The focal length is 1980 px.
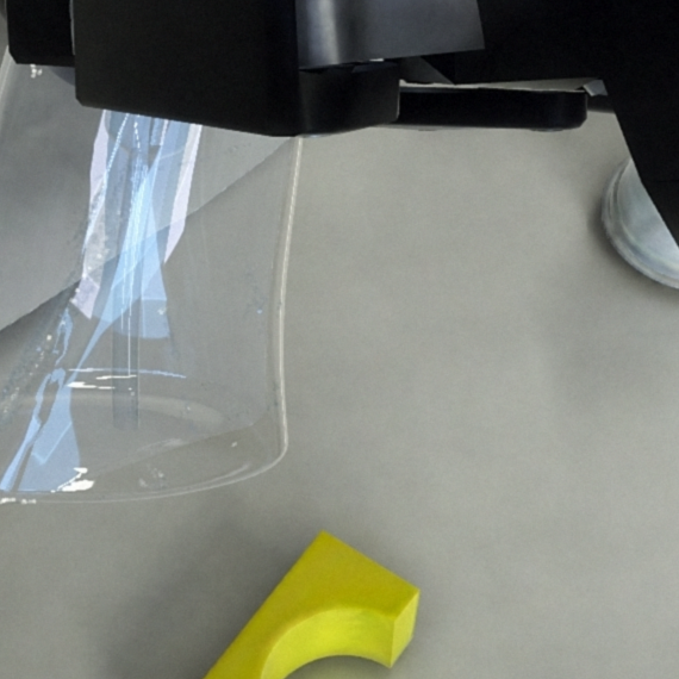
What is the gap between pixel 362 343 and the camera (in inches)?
21.63

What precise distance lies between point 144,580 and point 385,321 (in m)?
0.100

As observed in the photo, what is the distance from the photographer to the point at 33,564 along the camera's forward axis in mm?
514

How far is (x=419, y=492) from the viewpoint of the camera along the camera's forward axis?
1.732 feet

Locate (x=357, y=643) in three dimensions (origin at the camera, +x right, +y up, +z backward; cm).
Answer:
(0.5, -7.6, -49.6)

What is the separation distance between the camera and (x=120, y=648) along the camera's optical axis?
19.85 inches

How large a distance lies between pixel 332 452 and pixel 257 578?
4.1 centimetres

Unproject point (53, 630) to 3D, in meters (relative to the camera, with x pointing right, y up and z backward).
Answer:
(-0.072, -0.073, -0.506)

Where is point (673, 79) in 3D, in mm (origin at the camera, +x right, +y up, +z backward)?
(41, 32, -243)

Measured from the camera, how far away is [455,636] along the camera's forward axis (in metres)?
0.508

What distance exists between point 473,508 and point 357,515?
0.031 m

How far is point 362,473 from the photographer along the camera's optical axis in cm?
53.0

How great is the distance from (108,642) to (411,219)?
0.494 feet

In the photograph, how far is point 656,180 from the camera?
0.829ft

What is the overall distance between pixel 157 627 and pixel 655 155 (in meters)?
0.287

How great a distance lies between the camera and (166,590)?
0.512 m

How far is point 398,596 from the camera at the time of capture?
47.8 cm
